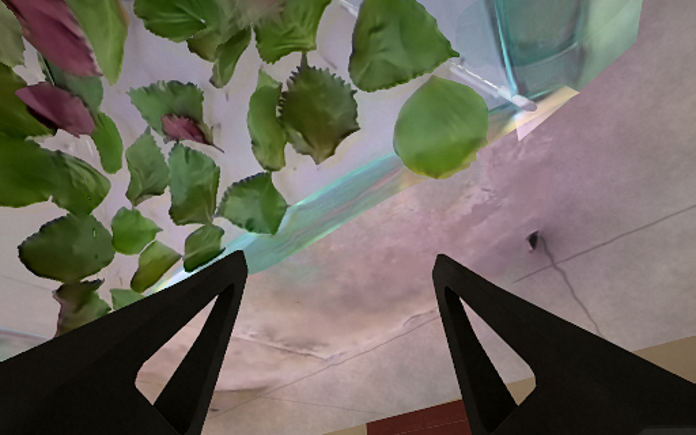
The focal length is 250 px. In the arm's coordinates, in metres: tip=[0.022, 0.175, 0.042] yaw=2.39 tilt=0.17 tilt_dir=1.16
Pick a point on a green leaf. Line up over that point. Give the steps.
Green leaf: pixel (272, 155)
Going straight down, the gripper lands at: (334, 150)
Gap right in the image ≈ -0.053 m
Gap up in the image ≈ -0.010 m
Image right, in the arm's axes = (cos(yaw), sin(yaw)) = (cos(2.39), sin(2.39)) = (-0.731, 0.683)
Image up, in the arm's axes = (-sin(yaw), cos(yaw)) = (-0.683, -0.731)
Move = gap right * image right + gap up * image up = -0.053 * (-0.731, 0.683) + (-0.010) * (-0.683, -0.731) = (0.046, -0.029) m
New position = tip + move = (0.022, 0.175) + (0.046, -0.029) = (0.068, 0.146) m
Length of the move = sqrt(0.046^2 + (-0.029)^2) = 0.054 m
Lined up to begin with (within 0.02 m)? 0.054 >= 0.02, so no
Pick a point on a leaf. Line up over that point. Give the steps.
Leaf: pixel (379, 33)
Going straight down, the gripper lands at: (334, 150)
Gap right in the image ≈ 0.032 m
Gap up in the image ≈ 0.075 m
Image right, in the arm's axes = (cos(yaw), sin(yaw)) = (cos(2.39), sin(2.39)) = (-0.731, 0.683)
Image up, in the arm's axes = (-sin(yaw), cos(yaw)) = (-0.683, -0.731)
Move = gap right * image right + gap up * image up = 0.032 * (-0.731, 0.683) + 0.075 * (-0.683, -0.731) = (-0.075, -0.033) m
New position = tip + move = (0.022, 0.175) + (-0.075, -0.033) = (-0.053, 0.142) m
Length of the move = sqrt((-0.075)^2 + (-0.033)^2) = 0.082 m
Lined up to begin with (within 0.02 m)? 0.082 >= 0.02, so no
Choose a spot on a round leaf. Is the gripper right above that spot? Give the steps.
Round leaf: pixel (432, 121)
Going straight down, the gripper lands at: (334, 150)
Gap right in the image ≈ 0.068 m
Gap up in the image ≈ 0.030 m
Image right, in the arm's axes = (cos(yaw), sin(yaw)) = (cos(2.39), sin(2.39)) = (-0.731, 0.683)
Image up, in the arm's axes = (-sin(yaw), cos(yaw)) = (-0.683, -0.731)
Move = gap right * image right + gap up * image up = 0.068 * (-0.731, 0.683) + 0.030 * (-0.683, -0.731) = (-0.070, 0.025) m
New position = tip + move = (0.022, 0.175) + (-0.070, 0.025) = (-0.048, 0.200) m
Length of the move = sqrt((-0.070)^2 + 0.025^2) = 0.074 m
Lined up (within 0.02 m)? 0.074 >= 0.02, so no
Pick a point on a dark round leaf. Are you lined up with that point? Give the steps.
Dark round leaf: pixel (67, 241)
Going straight down, the gripper lands at: (334, 150)
Gap right in the image ≈ -0.304 m
Gap up in the image ≈ -0.125 m
Image right, in the arm's axes = (cos(yaw), sin(yaw)) = (cos(2.39), sin(2.39)) = (-0.731, 0.683)
Image up, in the arm's axes = (-sin(yaw), cos(yaw)) = (-0.683, -0.731)
Move = gap right * image right + gap up * image up = -0.304 * (-0.731, 0.683) + (-0.125) * (-0.683, -0.731) = (0.308, -0.116) m
New position = tip + move = (0.022, 0.175) + (0.308, -0.116) = (0.330, 0.059) m
Length of the move = sqrt(0.308^2 + (-0.116)^2) = 0.329 m
Lined up (within 0.02 m)? 0.329 >= 0.02, so no
